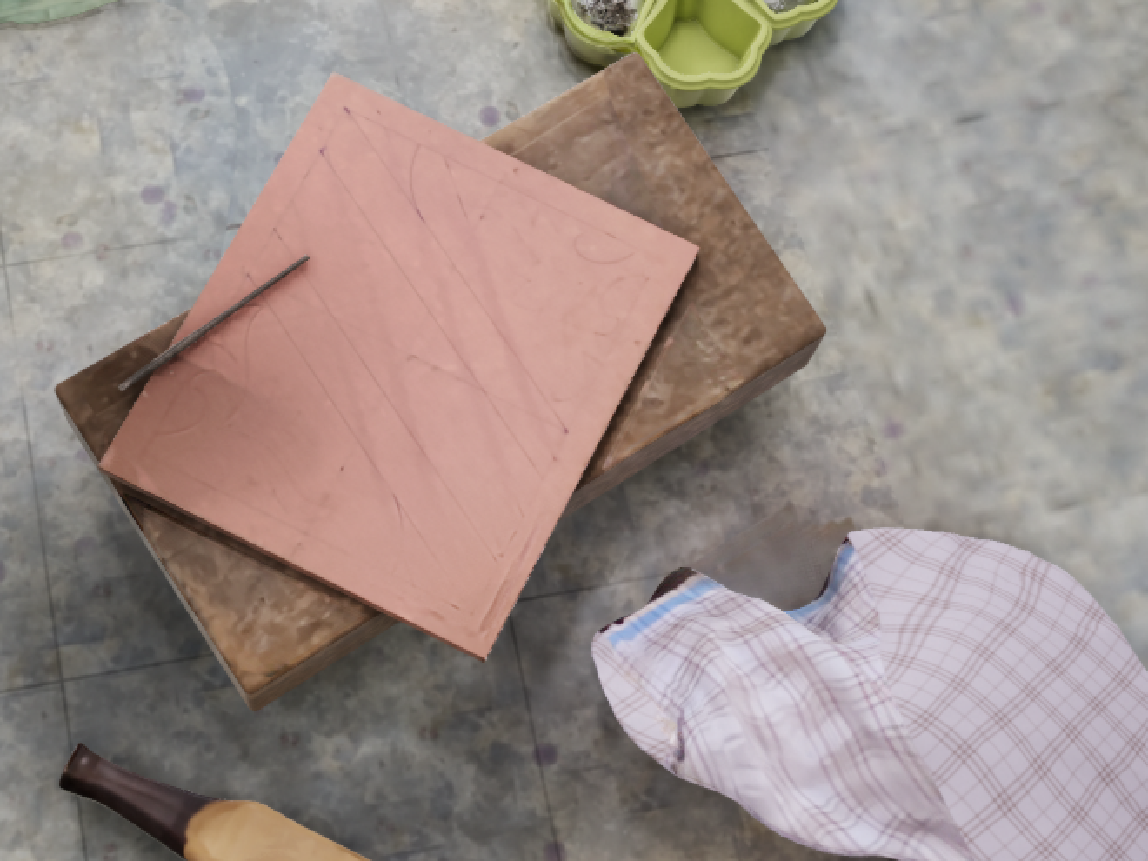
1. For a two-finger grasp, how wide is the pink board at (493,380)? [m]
0.28
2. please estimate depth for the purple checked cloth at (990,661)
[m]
1.30
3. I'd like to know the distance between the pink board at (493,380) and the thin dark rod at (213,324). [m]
0.18
